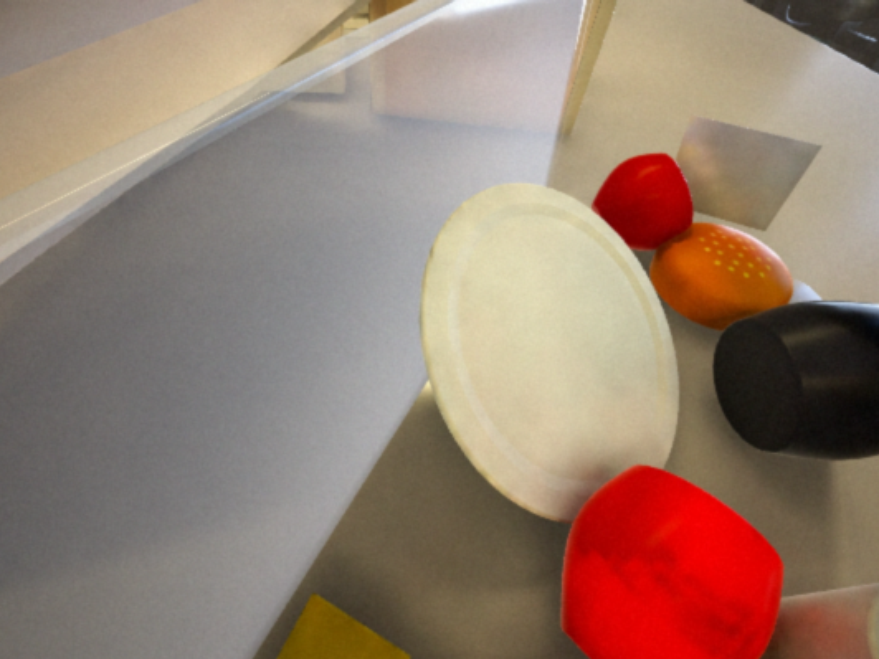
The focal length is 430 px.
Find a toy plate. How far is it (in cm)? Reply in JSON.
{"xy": [555, 380], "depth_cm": 13.7}
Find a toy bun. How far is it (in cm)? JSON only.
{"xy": [737, 270], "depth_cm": 18.7}
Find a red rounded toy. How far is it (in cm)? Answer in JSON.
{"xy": [691, 588], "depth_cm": 9.0}
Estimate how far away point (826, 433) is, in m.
0.129
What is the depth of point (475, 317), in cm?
12.7
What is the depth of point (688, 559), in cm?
9.3
